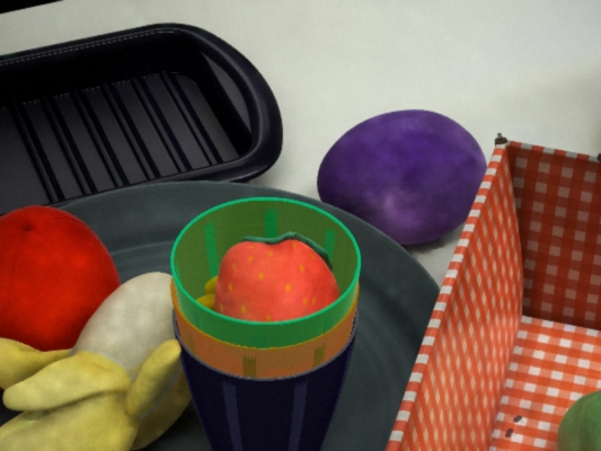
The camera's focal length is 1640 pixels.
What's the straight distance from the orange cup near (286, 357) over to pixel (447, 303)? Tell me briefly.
Somewhere around 73mm.

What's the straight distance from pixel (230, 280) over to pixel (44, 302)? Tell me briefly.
Somewhere around 101mm.

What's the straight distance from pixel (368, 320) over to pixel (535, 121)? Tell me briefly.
Somewhere around 201mm.

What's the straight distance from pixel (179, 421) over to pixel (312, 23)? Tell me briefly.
Somewhere around 345mm.

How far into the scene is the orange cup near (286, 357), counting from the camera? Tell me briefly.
About 653mm.

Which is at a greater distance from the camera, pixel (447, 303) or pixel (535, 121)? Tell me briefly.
Pixel (535, 121) is farther.

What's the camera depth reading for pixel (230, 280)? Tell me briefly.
It's about 670mm away.

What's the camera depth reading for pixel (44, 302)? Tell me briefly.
Depth: 723mm.

